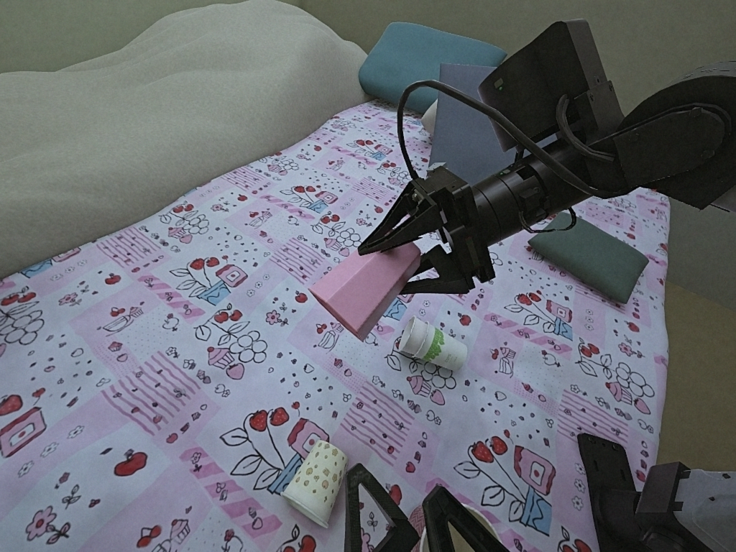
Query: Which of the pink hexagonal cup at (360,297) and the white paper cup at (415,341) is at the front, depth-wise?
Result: the pink hexagonal cup
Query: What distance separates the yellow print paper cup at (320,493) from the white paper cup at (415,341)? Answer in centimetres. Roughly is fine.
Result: approx. 25 cm
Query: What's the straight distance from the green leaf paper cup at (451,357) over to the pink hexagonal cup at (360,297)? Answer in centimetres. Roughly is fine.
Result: approx. 31 cm
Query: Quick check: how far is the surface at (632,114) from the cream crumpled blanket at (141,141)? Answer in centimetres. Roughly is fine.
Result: approx. 90 cm
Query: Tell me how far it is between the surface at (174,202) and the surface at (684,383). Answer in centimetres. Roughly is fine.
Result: approx. 187 cm
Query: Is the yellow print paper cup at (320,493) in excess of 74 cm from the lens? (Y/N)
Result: N
